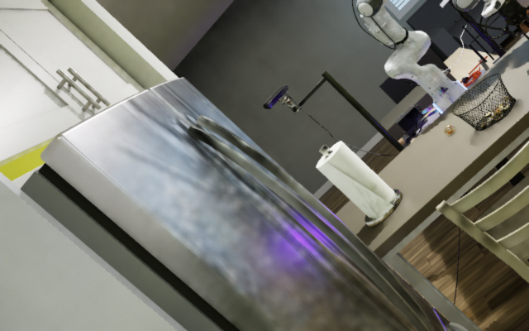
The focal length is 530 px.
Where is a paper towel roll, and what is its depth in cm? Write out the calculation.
Location: (345, 165)
Edge pixels: (329, 155), (388, 210)
Span in pixels = sqrt((388 - 329)**2 + (210 - 155)**2) = 81 px
Physical span ~ 29.4 cm
Depth = focal length * physical span / span in pixels = 530 * 29.4 / 81 = 192.4 cm
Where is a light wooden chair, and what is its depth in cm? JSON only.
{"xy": [498, 227], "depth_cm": 189.8}
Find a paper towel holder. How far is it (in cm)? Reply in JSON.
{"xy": [369, 223], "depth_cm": 200.2}
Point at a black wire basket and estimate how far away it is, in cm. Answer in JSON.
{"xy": [478, 123], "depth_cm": 182.4}
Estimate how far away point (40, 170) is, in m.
0.876
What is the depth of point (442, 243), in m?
3.460
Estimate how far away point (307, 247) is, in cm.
122.5
